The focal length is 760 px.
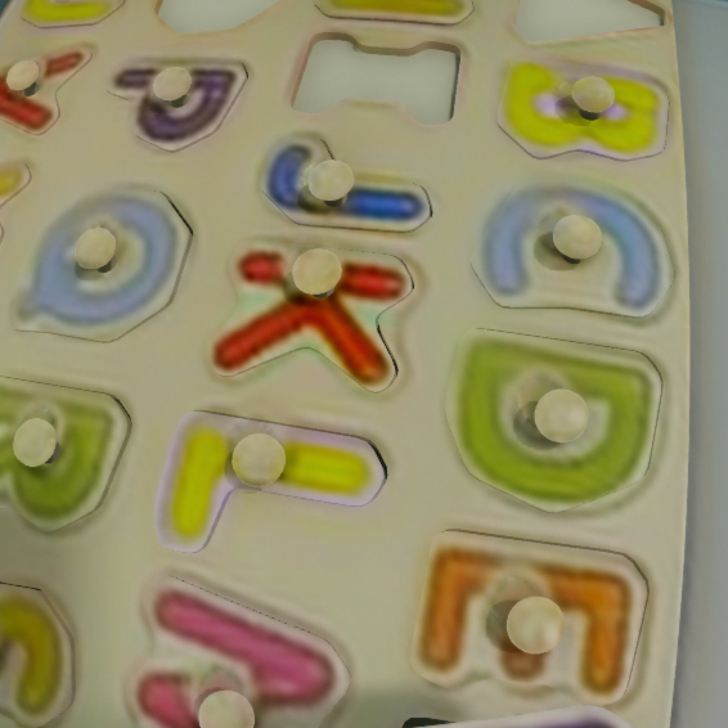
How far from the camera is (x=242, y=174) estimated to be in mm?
178

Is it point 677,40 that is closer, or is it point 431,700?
point 431,700

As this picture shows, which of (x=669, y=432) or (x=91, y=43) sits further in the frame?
(x=91, y=43)

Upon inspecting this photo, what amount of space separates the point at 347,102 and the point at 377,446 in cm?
9.0

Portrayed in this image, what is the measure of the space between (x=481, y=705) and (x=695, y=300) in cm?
9.9

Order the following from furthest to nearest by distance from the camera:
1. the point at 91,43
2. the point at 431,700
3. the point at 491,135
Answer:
1. the point at 91,43
2. the point at 491,135
3. the point at 431,700

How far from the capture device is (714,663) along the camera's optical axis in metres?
0.13

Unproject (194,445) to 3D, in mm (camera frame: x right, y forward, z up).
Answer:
(-35, 151, -16)

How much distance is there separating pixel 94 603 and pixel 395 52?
0.502ft

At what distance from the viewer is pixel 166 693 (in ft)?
0.43

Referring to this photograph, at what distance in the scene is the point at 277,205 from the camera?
172mm

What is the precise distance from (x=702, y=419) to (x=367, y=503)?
0.07 metres

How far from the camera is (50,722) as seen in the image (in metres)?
0.13

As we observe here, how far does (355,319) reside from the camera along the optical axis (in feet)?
0.52

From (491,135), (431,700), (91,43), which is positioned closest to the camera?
(431,700)

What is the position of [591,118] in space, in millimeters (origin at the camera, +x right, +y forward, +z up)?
(54, 171, 60)

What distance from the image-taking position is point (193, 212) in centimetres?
17.5

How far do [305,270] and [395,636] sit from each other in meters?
0.07

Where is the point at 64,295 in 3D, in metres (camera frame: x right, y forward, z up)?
(-0.071, 0.170, 0.017)

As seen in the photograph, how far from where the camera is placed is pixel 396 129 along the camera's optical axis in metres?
0.18

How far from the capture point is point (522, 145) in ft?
0.56

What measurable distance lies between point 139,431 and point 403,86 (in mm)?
107
